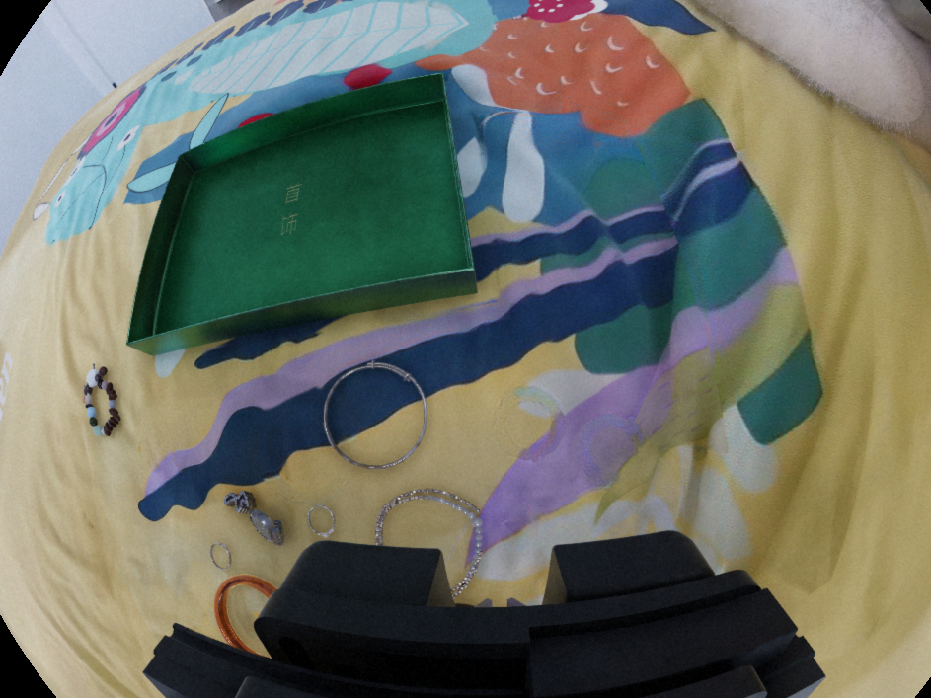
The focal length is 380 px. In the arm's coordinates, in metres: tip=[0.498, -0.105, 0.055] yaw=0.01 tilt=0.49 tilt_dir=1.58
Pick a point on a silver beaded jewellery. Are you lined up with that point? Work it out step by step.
Silver beaded jewellery: at (478, 530)
Spot straight below the gripper: (498, 560)
Error right in the picture ≈ -0.012 m
Error up in the picture ≈ 0.020 m
Picture right, in the arm's axes = (cos(yaw), sin(yaw)) = (cos(0.01), sin(0.01)) = (1.000, 0.010)
Picture up, in the arm's axes = (-sin(yaw), cos(yaw)) = (-0.010, 1.000)
Move = error right * picture right + error up * picture up = -0.012 * (1.000, 0.010) + 0.020 * (-0.010, 1.000) = (-0.012, 0.020) m
Target = tip + move = (0.498, -0.105) + (-0.012, 0.020) = (0.486, -0.085) m
Length of the move = sqrt((-0.012)^2 + 0.020^2) = 0.023 m
Lined up (within 0.02 m)? 0.023 >= 0.02, so no
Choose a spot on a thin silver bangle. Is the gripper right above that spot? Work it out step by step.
Thin silver bangle: at (407, 376)
Spot straight below the gripper: (498, 560)
Error right in the picture ≈ -0.055 m
Error up in the picture ≈ 0.115 m
Picture right, in the arm's axes = (cos(yaw), sin(yaw)) = (cos(0.01), sin(0.01)) = (1.000, 0.010)
Picture up, in the arm's axes = (-sin(yaw), cos(yaw)) = (-0.010, 1.000)
Move = error right * picture right + error up * picture up = -0.055 * (1.000, 0.010) + 0.115 * (-0.010, 1.000) = (-0.056, 0.114) m
Target = tip + move = (0.498, -0.105) + (-0.056, 0.114) = (0.442, 0.009) m
Length of the move = sqrt((-0.056)^2 + 0.114^2) = 0.127 m
Lined up (within 0.02 m)? 0.127 >= 0.02, so no
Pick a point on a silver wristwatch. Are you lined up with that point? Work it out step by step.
Silver wristwatch: at (263, 520)
Spot straight below the gripper: (498, 560)
Error right in the picture ≈ -0.145 m
Error up in the picture ≈ 0.019 m
Picture right, in the arm's axes = (cos(yaw), sin(yaw)) = (cos(0.01), sin(0.01)) = (1.000, 0.010)
Picture up, in the arm's axes = (-sin(yaw), cos(yaw)) = (-0.010, 1.000)
Move = error right * picture right + error up * picture up = -0.145 * (1.000, 0.010) + 0.019 * (-0.010, 1.000) = (-0.145, 0.018) m
Target = tip + move = (0.498, -0.105) + (-0.145, 0.018) = (0.353, -0.087) m
Length of the move = sqrt((-0.145)^2 + 0.018^2) = 0.146 m
Lined up (within 0.02 m)? 0.146 >= 0.02, so no
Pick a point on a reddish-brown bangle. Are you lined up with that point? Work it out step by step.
Reddish-brown bangle: at (226, 634)
Spot straight below the gripper: (498, 560)
Error right in the picture ≈ -0.196 m
Error up in the picture ≈ -0.080 m
Picture right, in the arm's axes = (cos(yaw), sin(yaw)) = (cos(0.01), sin(0.01)) = (1.000, 0.010)
Picture up, in the arm's axes = (-sin(yaw), cos(yaw)) = (-0.010, 1.000)
Move = error right * picture right + error up * picture up = -0.196 * (1.000, 0.010) + (-0.080) * (-0.010, 1.000) = (-0.195, -0.082) m
Target = tip + move = (0.498, -0.105) + (-0.195, -0.082) = (0.303, -0.187) m
Length of the move = sqrt((-0.195)^2 + (-0.082)^2) = 0.212 m
Lined up (within 0.02 m)? 0.212 >= 0.02, so no
